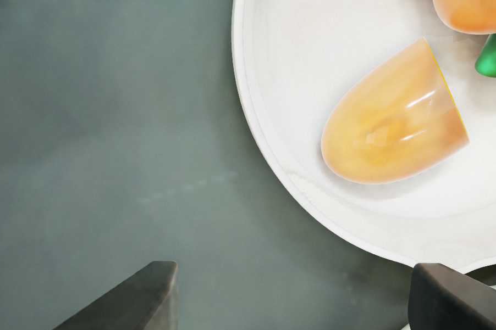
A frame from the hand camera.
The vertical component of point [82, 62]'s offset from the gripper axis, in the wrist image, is 2.3 centimeters up.
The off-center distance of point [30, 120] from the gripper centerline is 6.5 centimeters left.
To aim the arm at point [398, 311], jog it 4.2 centimeters right and 5.2 centimeters down.
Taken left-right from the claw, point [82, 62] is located 5.1 centimeters left.
